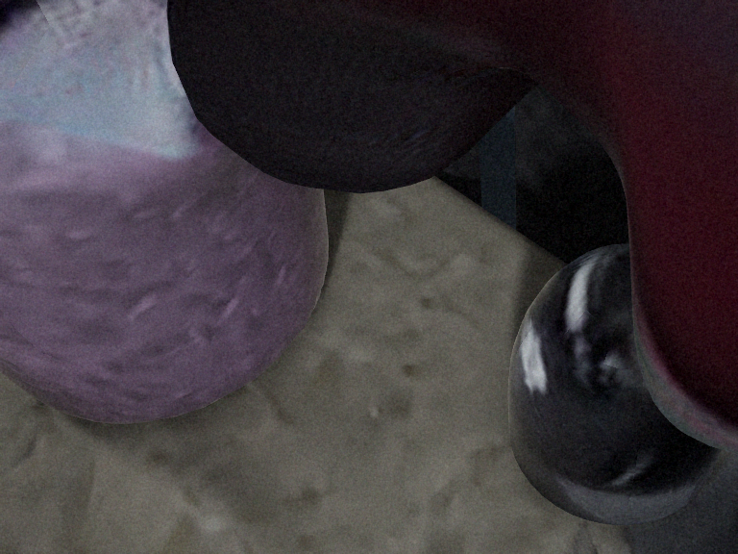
viewer distance to pixel (381, 45):
0.102 metres
range delta pixel (90, 391) minus pixel (125, 146):
0.073 metres
pixel (90, 391) to pixel (48, 167) straight line:
0.087 metres
lens-to-pixel (603, 138) distance:
0.086 metres
range to pixel (521, 34):
0.093 metres
pixel (14, 101)–pixel (603, 138) distance:
0.081 metres
sensor-to-pixel (14, 101) distance:
0.117 metres
